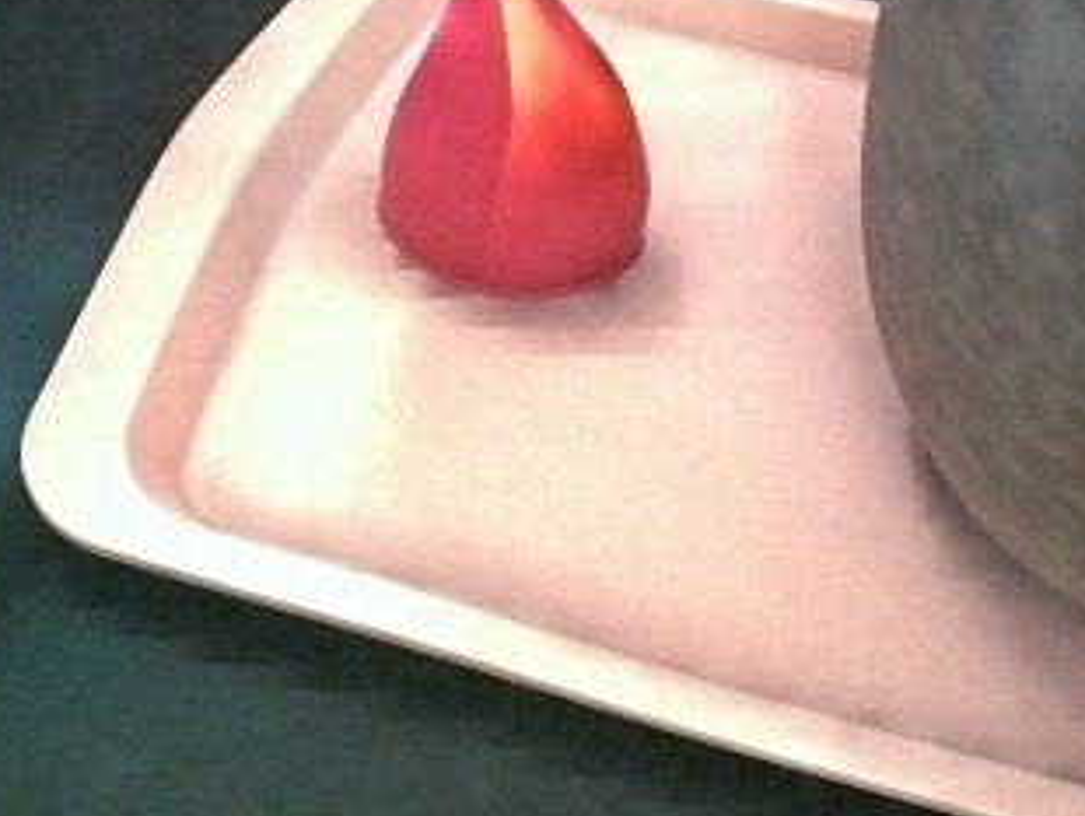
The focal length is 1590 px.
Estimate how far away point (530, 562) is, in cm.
20.6
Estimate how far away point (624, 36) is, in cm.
28.6
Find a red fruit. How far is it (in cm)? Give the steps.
Position in the image: (519, 141)
Edge pixels: (463, 290), (590, 35)
Size in pixels = sqrt((590 - 463)^2 + (290 - 35)^2) = 285 px
True size: about 4.3 cm
Depth = focal length * true size / size in pixels = 1590 * 4.3 / 285 = 24.0 cm
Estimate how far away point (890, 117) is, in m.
0.180
